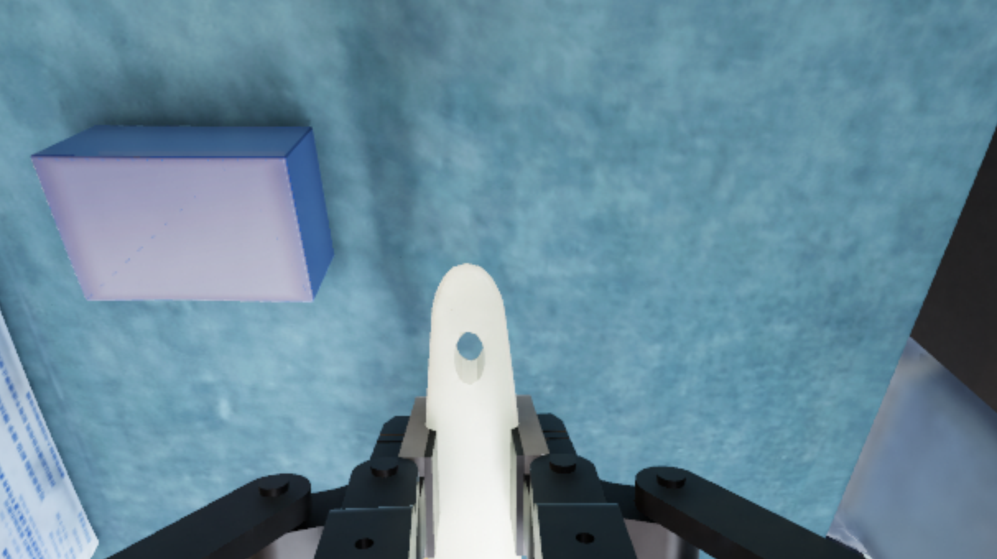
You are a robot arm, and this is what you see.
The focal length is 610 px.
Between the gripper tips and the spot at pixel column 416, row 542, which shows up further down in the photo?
the spot at pixel column 416, row 542
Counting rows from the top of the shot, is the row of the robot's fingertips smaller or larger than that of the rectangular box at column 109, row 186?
larger
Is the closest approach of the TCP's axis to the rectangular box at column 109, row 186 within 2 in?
no
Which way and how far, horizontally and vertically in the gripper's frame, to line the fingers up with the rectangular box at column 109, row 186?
left by 4.7 in, then up by 2.4 in
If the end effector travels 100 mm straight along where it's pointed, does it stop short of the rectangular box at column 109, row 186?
no
